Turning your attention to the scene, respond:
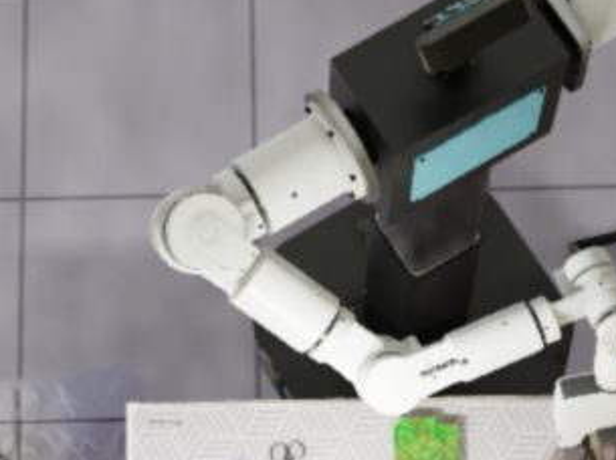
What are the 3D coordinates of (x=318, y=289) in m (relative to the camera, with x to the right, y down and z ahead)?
(0.014, 0.084, 3.430)

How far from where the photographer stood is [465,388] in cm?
441.1

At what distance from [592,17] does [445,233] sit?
21.12 inches

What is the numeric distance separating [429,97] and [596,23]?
0.281 m

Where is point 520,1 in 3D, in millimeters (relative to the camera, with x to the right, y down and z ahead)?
(273, -295, 3157)

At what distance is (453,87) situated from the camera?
331.5 cm

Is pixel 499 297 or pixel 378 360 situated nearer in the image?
pixel 378 360

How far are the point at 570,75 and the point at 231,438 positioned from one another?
0.814m

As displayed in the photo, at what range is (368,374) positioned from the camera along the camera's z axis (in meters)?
3.409

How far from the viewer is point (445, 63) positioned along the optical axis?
314.3 centimetres

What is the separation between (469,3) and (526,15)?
85 millimetres

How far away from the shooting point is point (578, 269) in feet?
11.258

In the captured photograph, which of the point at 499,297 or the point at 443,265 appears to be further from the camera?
the point at 499,297

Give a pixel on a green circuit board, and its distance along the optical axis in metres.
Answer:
(421, 450), 3.763 metres

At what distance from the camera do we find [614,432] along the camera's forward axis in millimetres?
3635

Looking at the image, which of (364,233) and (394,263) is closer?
(394,263)

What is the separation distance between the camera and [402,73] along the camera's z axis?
332.2 centimetres

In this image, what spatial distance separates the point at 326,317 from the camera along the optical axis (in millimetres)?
3414
